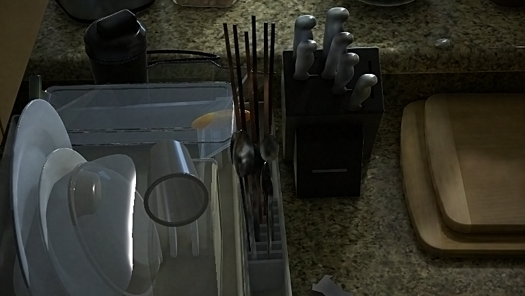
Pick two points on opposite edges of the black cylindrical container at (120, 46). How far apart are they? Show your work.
Physical size: about 9.1 cm
Edges: (84, 47), (146, 46)
Size in the image = sqrt((146 - 84)^2 + (47 - 46)^2) = 62 px
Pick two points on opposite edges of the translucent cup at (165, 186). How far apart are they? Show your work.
Physical size: about 7.1 cm
Edges: (143, 198), (196, 171)
Size in the image = sqrt((196 - 143)^2 + (198 - 171)^2) = 59 px
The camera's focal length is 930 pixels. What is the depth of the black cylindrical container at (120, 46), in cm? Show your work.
Depth = focal length * physical size / size in the image = 930 * 9.1 / 62 = 136.5 cm
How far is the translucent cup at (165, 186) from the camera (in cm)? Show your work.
Depth = focal length * physical size / size in the image = 930 * 7.1 / 59 = 111.9 cm
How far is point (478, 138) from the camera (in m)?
1.432
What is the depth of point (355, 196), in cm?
138.8
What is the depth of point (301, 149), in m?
1.322
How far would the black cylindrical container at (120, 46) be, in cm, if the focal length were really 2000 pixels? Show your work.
Depth = focal length * physical size / size in the image = 2000 * 9.1 / 62 = 293.5 cm
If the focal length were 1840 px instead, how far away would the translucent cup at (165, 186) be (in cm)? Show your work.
Depth = focal length * physical size / size in the image = 1840 * 7.1 / 59 = 221.4 cm
